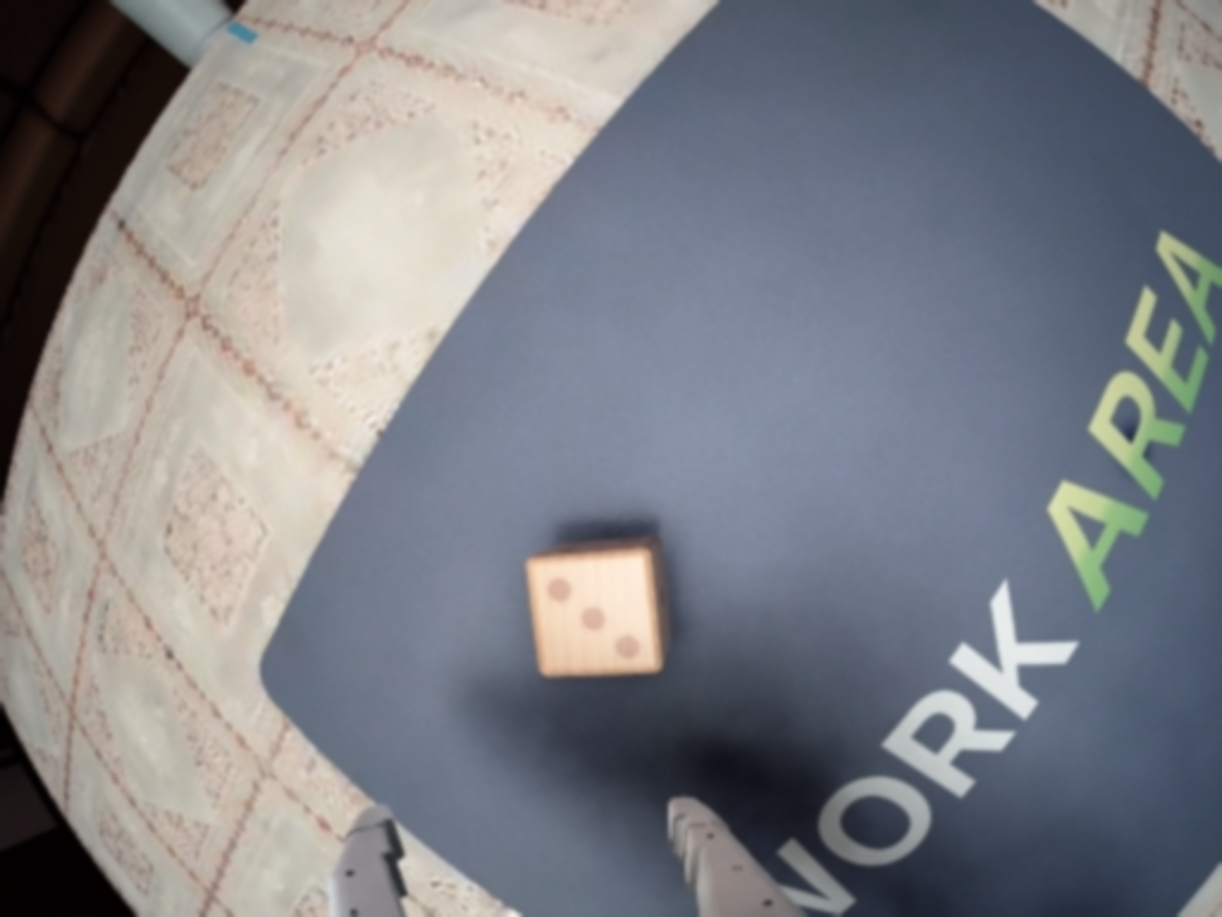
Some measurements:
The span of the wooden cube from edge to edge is 1.3 in.
